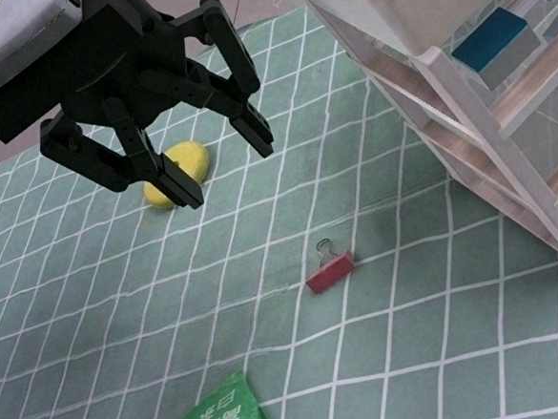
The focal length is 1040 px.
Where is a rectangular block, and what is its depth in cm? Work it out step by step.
Pixel: (511, 45)
Opposite edges: (468, 76), (524, 20)
Span in the image = √((524 − 468)² + (76 − 20)²) = 79 px
True span ≈ 5.1 cm
Distance = focal length × true span / span in the image = 1040 × 5.1 / 79 = 67.1 cm
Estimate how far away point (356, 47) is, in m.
0.610
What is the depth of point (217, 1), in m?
0.595
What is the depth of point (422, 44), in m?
0.484
